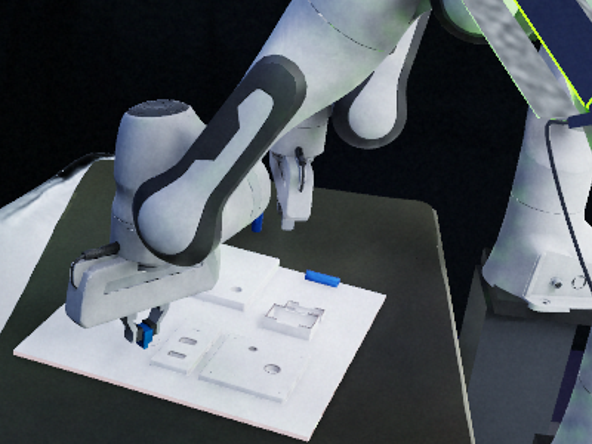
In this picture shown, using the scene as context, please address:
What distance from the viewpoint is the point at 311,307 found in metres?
1.589

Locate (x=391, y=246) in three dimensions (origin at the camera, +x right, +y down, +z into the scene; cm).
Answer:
(15.3, 3.9, 181.3)

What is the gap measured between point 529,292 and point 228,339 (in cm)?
47.1

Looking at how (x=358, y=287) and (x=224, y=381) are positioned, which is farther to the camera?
(x=358, y=287)

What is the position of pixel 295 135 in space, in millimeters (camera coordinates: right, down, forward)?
(-1, -122, 1593)

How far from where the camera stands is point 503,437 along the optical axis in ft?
5.808

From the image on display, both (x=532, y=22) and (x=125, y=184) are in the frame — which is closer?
(x=532, y=22)

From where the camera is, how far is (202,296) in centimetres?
156.3

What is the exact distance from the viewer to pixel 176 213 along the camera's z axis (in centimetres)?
114.1

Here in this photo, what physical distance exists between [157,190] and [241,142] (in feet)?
0.350

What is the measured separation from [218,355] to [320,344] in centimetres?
15.0

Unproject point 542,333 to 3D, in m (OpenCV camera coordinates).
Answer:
(0.370, 0.168, 1.688)

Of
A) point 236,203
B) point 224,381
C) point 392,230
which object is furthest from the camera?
point 392,230

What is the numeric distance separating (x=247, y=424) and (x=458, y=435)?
25.6 cm

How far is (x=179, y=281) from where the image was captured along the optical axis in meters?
1.363

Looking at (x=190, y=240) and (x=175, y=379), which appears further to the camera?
(x=175, y=379)

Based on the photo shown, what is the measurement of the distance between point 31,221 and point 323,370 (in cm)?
125.4

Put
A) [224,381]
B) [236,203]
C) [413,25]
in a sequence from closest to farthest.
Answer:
[236,203] < [224,381] < [413,25]

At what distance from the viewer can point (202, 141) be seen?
1.123 meters

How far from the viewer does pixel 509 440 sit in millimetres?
1772

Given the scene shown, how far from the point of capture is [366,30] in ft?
3.522

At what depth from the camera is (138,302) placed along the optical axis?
1.328m

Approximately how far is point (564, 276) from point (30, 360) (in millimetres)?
771
